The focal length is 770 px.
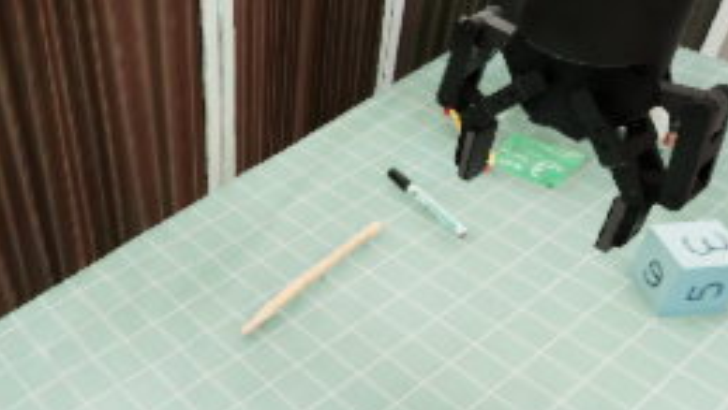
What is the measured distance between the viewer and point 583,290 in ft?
2.99

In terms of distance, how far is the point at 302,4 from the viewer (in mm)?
1291

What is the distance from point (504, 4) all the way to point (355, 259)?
0.33 m

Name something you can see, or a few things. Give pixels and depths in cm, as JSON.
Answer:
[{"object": "wooden stick", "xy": [282, 296], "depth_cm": 83.3}, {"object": "green packet", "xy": [527, 164], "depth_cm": 107.7}, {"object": "blue numbered cube", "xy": [684, 282], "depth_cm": 86.0}]

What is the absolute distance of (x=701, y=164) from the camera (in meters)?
0.43

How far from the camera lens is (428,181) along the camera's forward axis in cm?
104.6

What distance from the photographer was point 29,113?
0.95m

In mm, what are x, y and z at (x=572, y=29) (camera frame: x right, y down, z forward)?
(89, -80, 407)

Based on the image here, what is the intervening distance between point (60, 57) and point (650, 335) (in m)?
0.74

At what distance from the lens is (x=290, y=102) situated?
4.499 feet

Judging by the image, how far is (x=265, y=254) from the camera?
0.91 meters

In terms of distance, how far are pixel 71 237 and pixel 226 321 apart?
415 millimetres

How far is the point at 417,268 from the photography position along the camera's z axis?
0.91 metres

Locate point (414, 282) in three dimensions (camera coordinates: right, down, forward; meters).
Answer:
(0.048, 0.088, 0.895)
